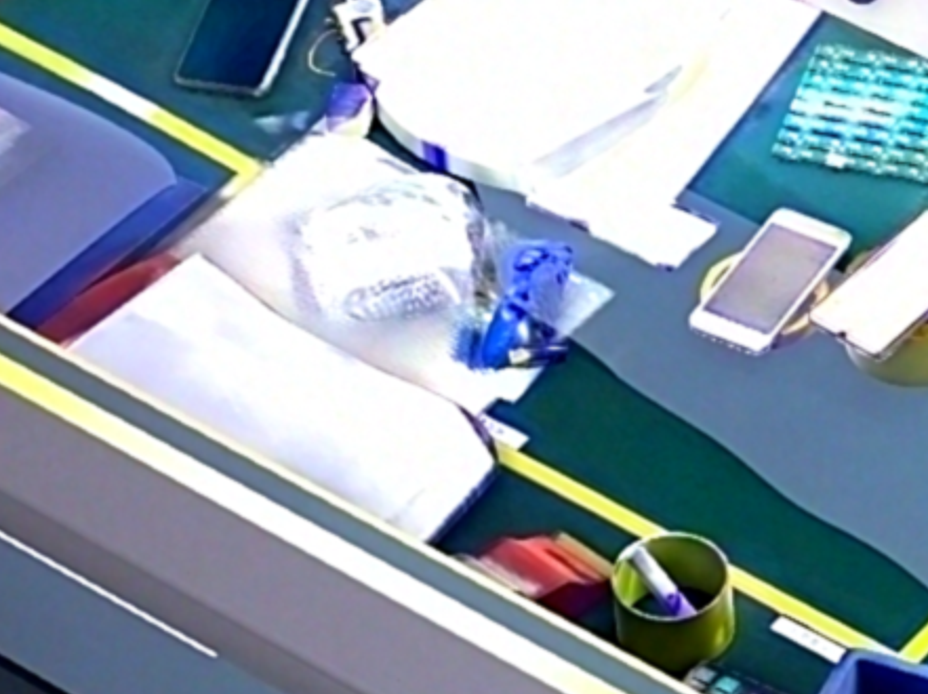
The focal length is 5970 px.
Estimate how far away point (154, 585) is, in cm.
260.1
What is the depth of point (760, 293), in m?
4.450
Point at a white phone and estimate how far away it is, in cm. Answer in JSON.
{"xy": [802, 249], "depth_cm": 447.9}
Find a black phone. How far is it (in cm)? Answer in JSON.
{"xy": [259, 32], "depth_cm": 471.3}
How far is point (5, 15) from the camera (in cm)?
476.2
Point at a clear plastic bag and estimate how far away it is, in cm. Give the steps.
Pixel: (436, 242)
Edge pixels: (324, 261), (483, 229)
Span in pixels = √((483 − 324)² + (261 − 229)²) = 162 px
Real span ≈ 12.4 cm
Depth = focal length × real span / span in pixels = 5970 × 12.4 / 162 = 457.0 cm
